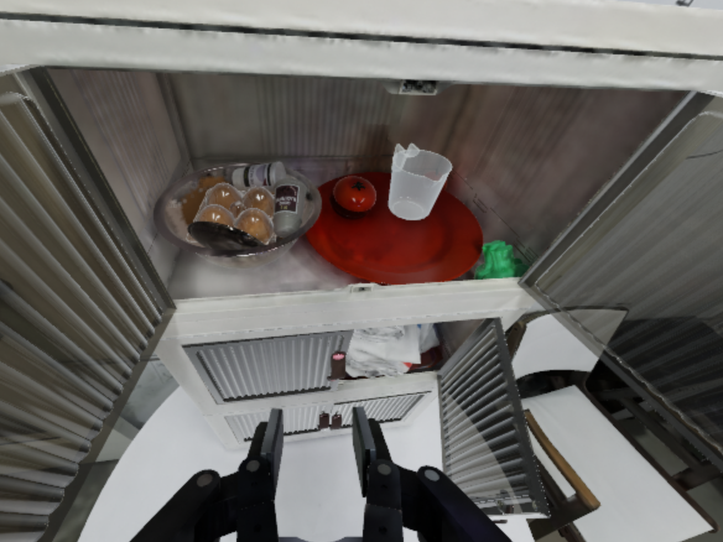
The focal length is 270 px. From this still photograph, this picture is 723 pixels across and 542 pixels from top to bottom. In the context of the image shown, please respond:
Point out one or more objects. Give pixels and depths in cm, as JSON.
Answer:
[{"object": "translucent measuring jug", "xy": [431, 168], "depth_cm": 43.2}, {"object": "toy tomato", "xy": [348, 199], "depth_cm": 40.2}, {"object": "toy pepper shaker", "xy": [286, 208], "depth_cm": 31.6}]

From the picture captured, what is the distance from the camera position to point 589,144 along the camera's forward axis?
0.303 meters

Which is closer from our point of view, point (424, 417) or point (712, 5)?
point (712, 5)

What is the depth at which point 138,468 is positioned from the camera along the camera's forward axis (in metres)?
0.597

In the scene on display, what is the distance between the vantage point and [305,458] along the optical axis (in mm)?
693

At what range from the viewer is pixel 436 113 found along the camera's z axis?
0.455 meters

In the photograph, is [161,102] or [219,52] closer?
[219,52]

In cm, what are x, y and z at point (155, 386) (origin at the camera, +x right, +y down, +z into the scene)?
(-78.4, 40.9, 95.8)

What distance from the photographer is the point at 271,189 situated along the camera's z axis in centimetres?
35.1

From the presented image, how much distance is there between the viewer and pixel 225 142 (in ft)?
1.282

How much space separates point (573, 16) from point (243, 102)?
1.244 ft

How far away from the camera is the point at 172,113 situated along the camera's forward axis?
1.046ft

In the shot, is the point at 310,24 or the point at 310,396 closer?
the point at 310,24

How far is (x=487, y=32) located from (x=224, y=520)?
24.2 cm

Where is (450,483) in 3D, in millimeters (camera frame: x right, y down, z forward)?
(30, 78, 124)

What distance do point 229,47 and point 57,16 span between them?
0.068 m

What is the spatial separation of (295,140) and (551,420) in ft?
4.764

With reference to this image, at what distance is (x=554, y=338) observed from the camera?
3.973 ft
